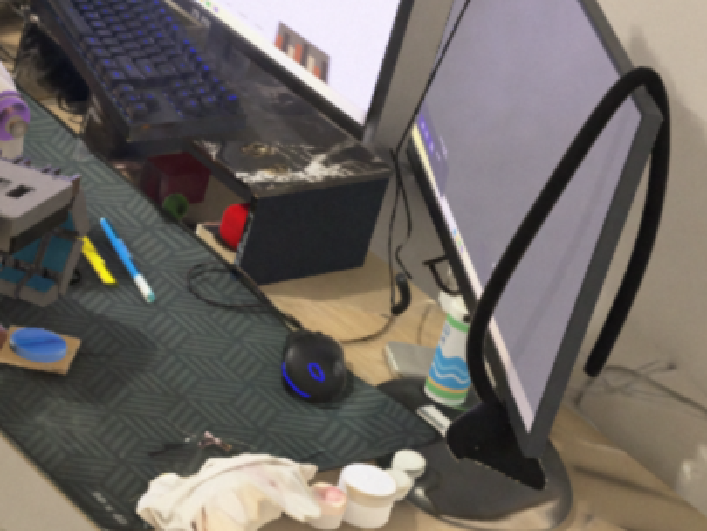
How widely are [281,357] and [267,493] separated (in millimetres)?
364

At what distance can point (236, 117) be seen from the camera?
2.90 m

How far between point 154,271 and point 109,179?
18.7cm

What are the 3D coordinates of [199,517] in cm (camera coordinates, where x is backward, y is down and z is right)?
(-241.1, 21.5, -13.1)

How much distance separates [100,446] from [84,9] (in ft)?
2.10

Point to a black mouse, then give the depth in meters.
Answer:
[306, 360], 2.726 meters

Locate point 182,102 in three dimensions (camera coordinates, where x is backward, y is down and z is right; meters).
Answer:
(-2.888, -0.167, -0.175)

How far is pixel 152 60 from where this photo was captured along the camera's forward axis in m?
2.95

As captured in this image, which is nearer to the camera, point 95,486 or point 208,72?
point 95,486

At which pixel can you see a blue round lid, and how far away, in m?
[41, 350], 2.648 m

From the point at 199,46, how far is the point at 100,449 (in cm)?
59.3

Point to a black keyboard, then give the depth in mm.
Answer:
(154,98), 2882 mm

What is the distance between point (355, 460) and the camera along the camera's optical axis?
2.63 metres

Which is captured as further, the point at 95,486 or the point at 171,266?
the point at 171,266

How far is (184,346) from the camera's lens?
9.040 ft

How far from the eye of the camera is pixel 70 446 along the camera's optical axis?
2.54 m

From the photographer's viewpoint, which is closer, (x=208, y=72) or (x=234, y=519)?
(x=234, y=519)

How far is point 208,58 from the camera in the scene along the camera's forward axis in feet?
9.73

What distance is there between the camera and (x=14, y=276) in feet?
8.75

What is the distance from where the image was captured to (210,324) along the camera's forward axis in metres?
2.81
